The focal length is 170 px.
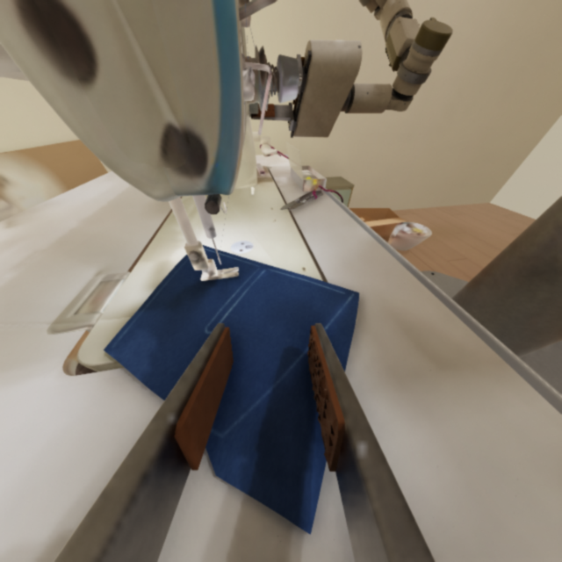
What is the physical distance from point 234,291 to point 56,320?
0.423 feet

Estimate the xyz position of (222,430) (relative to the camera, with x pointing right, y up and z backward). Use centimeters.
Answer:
(-2.7, -7.0, -8.0)

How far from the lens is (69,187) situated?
397 millimetres

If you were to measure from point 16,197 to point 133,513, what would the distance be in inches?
21.66

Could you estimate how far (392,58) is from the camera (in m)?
0.357

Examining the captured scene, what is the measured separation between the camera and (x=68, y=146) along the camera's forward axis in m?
0.411

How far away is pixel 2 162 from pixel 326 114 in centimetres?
58.8

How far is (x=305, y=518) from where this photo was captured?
0.063m

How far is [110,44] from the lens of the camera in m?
0.047

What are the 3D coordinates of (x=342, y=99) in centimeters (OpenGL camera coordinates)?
(11.5, 34.1, -32.3)

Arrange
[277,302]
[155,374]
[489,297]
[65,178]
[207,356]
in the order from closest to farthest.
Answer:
[207,356] → [155,374] → [277,302] → [489,297] → [65,178]

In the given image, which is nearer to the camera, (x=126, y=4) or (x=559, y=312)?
(x=126, y=4)

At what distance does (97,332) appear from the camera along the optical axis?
117 millimetres

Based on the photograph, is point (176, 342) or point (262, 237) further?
point (262, 237)

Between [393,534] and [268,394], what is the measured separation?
0.217ft

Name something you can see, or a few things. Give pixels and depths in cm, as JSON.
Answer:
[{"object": "thread snips", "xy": [295, 203], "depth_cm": 27.7}]

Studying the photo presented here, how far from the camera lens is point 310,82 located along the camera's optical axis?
0.953ft

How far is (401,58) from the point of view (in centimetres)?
33.9
